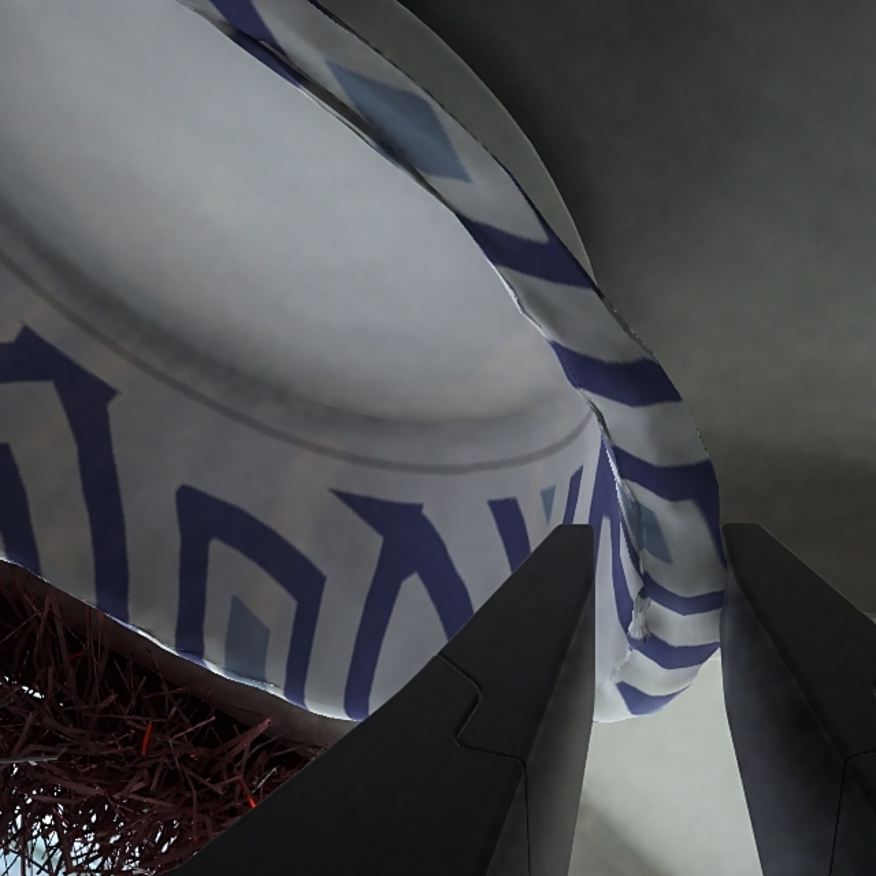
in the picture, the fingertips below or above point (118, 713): Above.
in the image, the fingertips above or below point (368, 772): Above.
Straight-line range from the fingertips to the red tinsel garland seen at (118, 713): 24.3 centimetres.
